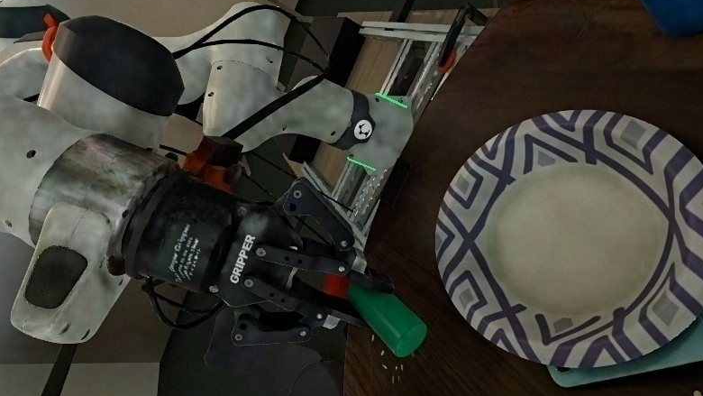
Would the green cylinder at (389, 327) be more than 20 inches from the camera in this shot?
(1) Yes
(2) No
(2) No
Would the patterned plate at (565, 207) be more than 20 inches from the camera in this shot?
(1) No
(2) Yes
(1) No
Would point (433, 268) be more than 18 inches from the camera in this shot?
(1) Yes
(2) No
(2) No
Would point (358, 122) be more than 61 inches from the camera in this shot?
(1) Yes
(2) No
(2) No
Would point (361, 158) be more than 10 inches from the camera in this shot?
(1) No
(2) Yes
(2) Yes
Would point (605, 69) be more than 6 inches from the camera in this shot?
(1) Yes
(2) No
(1) Yes
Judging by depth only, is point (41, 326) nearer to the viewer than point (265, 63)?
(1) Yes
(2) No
(1) Yes
